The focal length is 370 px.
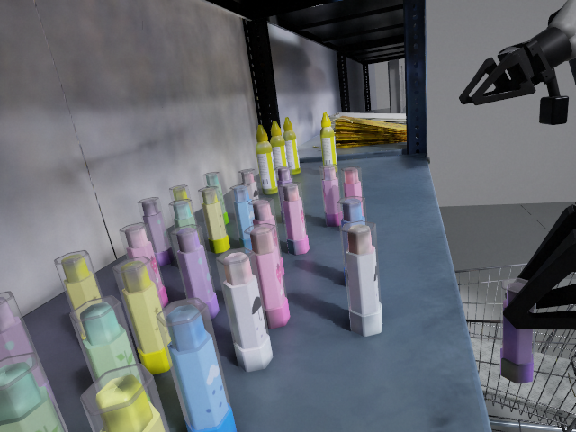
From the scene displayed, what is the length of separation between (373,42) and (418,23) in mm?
1158

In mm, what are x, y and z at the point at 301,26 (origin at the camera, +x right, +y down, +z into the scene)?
(45, -617, 1198)

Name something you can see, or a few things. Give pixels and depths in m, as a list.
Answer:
- white glue stick (255, 337): 0.223 m
- blue glue stick (202, 350): 0.161 m
- green glue stick (103, 337): 0.173 m
- shopping cart (553, 428): 1.366 m
- yellow glue bottle (325, 148): 0.747 m

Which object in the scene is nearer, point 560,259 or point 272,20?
point 560,259

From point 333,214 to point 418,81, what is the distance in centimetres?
52.0

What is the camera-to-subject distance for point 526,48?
0.52 metres

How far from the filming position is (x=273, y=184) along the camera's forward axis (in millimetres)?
659

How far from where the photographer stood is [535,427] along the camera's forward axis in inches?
54.43

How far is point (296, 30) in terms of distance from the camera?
122.8 centimetres

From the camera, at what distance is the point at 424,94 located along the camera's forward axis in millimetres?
818

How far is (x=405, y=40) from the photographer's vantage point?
0.81 m

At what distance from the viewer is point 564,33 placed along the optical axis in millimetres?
535

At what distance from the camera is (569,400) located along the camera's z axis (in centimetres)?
107.3

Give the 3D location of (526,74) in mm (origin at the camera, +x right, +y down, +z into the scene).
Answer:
(342, -204, 528)

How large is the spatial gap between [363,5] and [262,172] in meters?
0.74

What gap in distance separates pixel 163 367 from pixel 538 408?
1.25 m

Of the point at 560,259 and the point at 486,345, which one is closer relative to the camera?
the point at 560,259

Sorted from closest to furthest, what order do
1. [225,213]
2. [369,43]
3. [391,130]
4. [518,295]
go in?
[518,295]
[225,213]
[391,130]
[369,43]
